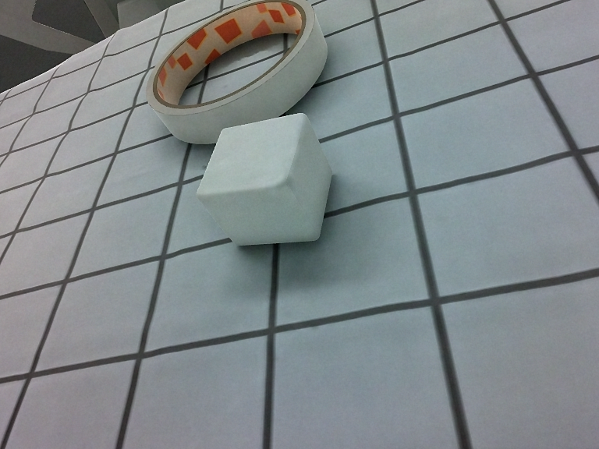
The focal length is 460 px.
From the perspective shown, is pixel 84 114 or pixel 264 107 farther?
pixel 84 114

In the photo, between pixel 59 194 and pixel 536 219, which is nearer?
pixel 536 219

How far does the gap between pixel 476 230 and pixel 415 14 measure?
126 millimetres

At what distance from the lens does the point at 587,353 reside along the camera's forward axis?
102 mm

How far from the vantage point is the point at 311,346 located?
5.06 inches

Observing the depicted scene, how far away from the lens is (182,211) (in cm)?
18.8

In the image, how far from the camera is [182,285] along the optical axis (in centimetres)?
16.2

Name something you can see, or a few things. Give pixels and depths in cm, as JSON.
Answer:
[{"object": "white cube", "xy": [246, 162], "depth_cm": 14.3}]

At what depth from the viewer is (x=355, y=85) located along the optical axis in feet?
0.643

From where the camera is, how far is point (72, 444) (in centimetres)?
14.0

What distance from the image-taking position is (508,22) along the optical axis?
182mm

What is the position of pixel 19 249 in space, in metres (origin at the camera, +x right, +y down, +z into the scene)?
(-0.132, 0.012, 0.217)

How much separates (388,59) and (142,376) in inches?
6.14

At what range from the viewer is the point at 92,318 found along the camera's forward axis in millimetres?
170

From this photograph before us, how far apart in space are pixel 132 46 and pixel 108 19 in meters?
0.287

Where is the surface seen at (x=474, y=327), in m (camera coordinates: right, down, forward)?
(0.044, 0.025, 0.115)

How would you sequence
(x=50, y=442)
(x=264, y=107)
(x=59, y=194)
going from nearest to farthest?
(x=50, y=442)
(x=264, y=107)
(x=59, y=194)

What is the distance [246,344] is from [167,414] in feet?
0.097
